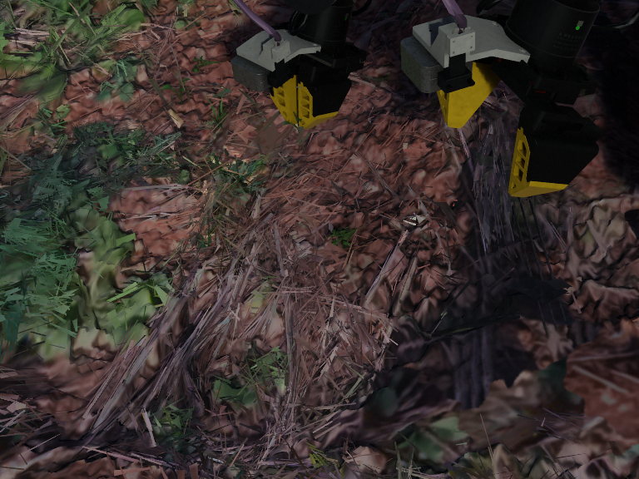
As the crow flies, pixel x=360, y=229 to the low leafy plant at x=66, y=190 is 0.3 m.
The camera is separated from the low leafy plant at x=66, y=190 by 1.6 m.
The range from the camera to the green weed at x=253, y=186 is 1.7 m.
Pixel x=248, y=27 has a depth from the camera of 1.9 m.
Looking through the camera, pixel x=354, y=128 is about 1.7 m away.
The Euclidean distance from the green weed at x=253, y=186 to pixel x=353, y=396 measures 0.3 m.
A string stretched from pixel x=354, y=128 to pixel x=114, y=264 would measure 0.3 m.
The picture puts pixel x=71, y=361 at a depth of 1.5 m.
